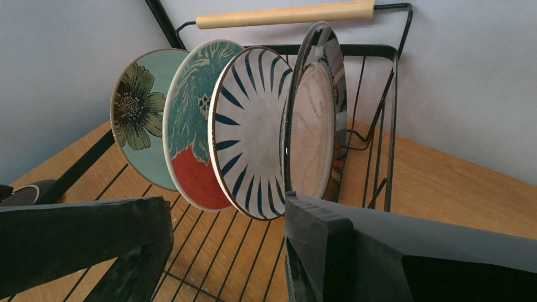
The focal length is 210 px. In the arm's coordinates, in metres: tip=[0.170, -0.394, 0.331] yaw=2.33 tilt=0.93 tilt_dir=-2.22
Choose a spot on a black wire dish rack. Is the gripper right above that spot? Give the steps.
Black wire dish rack: at (260, 16)
Where the gripper would land: (300, 292)
Error right in the picture: about -0.008 m
Error up in the picture: about 0.291 m
Picture right, in the arm's axes = (cos(yaw), sin(yaw)) = (cos(2.33), sin(2.33)) = (-0.688, 0.725)
Picture up, in the arm's axes = (-sin(yaw), cos(yaw)) = (-0.725, -0.688)
Move = error right * picture right + error up * picture up = -0.008 * (-0.688, 0.725) + 0.291 * (-0.725, -0.688) = (-0.205, -0.206) m
New position = tip + move = (0.170, -0.394) + (-0.205, -0.206) = (-0.035, -0.600) m
Length of the move = sqrt((-0.205)^2 + (-0.206)^2) = 0.291 m
Lined up (within 0.02 m)? 0.291 >= 0.02, so no
